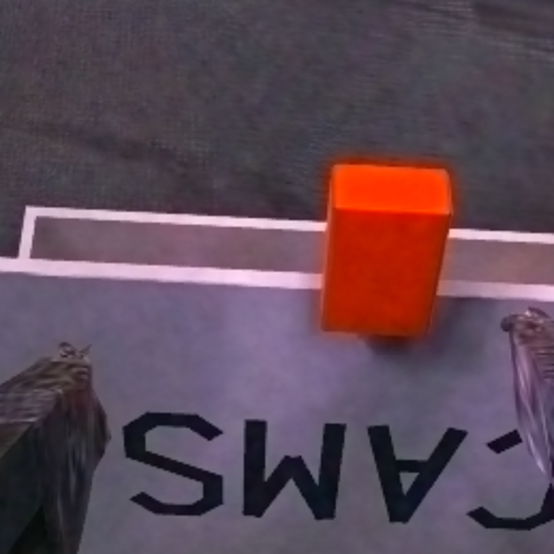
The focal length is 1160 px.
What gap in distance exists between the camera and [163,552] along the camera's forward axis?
0.250m

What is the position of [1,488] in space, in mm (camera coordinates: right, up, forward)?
(-26, -20, 109)

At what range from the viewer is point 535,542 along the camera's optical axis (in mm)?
243

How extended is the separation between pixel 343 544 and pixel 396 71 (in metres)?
0.179

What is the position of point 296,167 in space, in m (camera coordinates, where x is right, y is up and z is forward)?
(0.006, 0.033, 0.356)

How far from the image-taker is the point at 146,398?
21.3 cm

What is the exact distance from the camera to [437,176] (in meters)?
0.175

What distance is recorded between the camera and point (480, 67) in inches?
14.81

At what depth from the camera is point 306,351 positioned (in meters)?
0.203

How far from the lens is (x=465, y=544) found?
0.802 feet

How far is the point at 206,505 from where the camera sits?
0.778ft

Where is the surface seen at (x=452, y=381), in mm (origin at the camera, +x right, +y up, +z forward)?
(32, -19, 207)

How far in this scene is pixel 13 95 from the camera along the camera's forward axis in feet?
1.200
